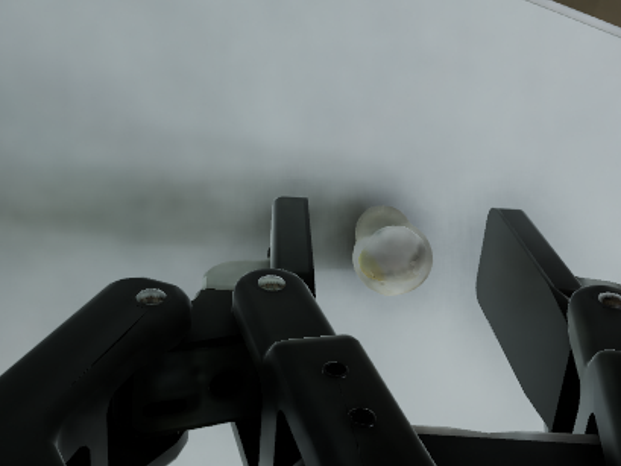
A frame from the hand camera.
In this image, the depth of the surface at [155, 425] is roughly 0.12 meters.
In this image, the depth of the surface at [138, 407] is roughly 0.11 meters.
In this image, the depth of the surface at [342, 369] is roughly 0.09 meters.
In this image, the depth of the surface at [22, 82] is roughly 0.16 meters.
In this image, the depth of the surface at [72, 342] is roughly 0.10 meters.
